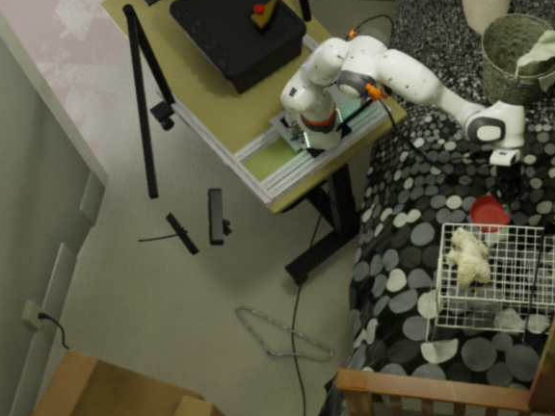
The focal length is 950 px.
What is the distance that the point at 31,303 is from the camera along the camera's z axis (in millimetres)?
3803

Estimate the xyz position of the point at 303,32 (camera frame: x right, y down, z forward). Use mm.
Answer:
(91, -623, 3354)

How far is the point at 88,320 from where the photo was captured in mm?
4083

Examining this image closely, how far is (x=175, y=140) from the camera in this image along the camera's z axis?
14.529ft

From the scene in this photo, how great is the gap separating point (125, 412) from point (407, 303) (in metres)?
1.091

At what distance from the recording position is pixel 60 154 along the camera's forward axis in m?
3.916

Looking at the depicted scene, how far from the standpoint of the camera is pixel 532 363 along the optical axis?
2902mm

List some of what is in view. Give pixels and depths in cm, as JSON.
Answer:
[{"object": "white plush toy", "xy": [475, 266], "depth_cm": 262.0}, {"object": "cloth", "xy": [543, 52], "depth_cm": 305.9}, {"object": "wire shelf", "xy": [443, 239], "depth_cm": 278.2}]

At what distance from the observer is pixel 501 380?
2879 millimetres

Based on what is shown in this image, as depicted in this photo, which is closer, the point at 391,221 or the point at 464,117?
the point at 464,117

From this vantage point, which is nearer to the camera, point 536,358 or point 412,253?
point 536,358

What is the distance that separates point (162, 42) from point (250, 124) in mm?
525

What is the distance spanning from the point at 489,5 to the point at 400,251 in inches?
40.24

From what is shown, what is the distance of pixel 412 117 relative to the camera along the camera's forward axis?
343.1cm

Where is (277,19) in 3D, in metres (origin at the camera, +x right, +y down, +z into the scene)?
(0.002, -0.676, 3.403)

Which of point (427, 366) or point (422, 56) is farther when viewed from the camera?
point (422, 56)

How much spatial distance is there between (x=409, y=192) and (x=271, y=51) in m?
0.693

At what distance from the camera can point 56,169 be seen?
153.29 inches
